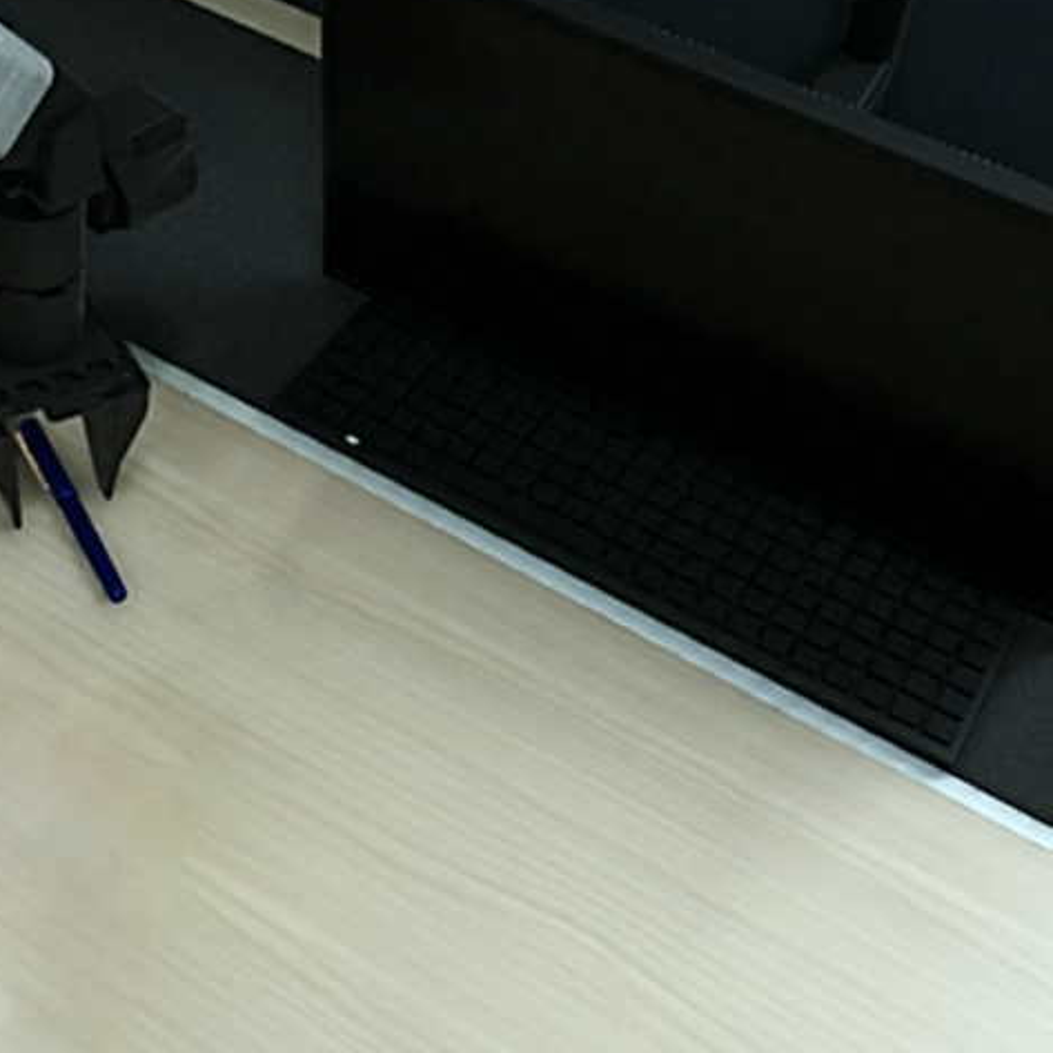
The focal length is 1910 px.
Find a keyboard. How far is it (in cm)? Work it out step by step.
Location: (842, 633)
Opposite edges: (314, 356), (988, 693)
Size in pixels = √((988 - 314)² + (693 - 356)²) = 754 px
True size ≈ 43.0 cm
Distance from the camera = focal length · true size / size in pixels = 1910 · 43.0 / 754 = 108.9 cm
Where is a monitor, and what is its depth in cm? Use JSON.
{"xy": [782, 230], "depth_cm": 96.9}
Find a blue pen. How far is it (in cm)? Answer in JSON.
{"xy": [74, 506], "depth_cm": 108.4}
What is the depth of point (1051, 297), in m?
0.90
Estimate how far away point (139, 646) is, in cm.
103.5
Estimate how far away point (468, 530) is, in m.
1.11
